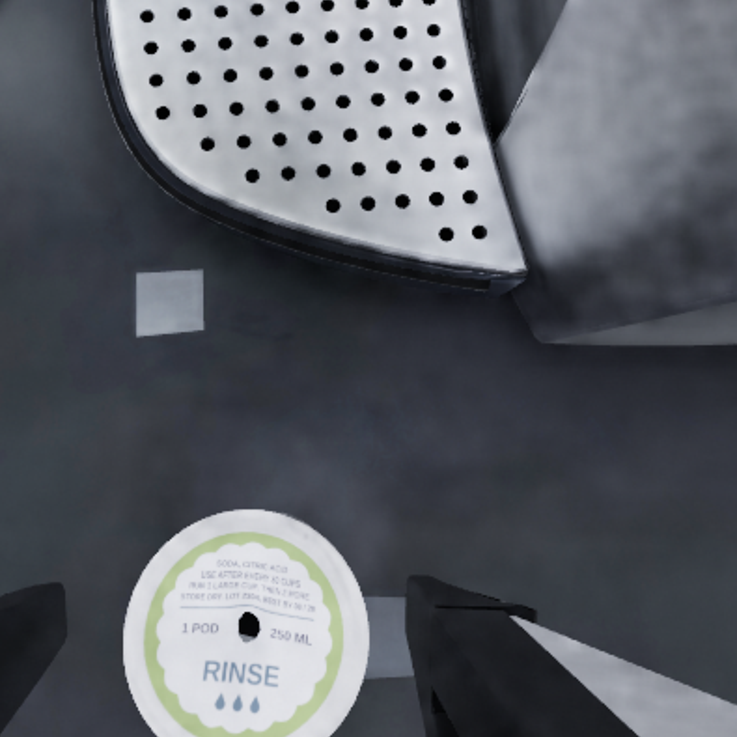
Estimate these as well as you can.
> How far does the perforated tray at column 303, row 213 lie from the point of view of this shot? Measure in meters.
Roughly 0.147 m.
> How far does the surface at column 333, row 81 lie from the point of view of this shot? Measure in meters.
Roughly 0.149 m.
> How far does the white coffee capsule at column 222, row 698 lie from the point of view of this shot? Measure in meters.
Roughly 0.132 m.
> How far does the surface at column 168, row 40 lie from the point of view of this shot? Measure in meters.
Roughly 0.148 m.
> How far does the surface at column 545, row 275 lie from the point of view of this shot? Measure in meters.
Roughly 0.147 m.
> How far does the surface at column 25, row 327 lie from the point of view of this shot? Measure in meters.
Roughly 0.174 m.
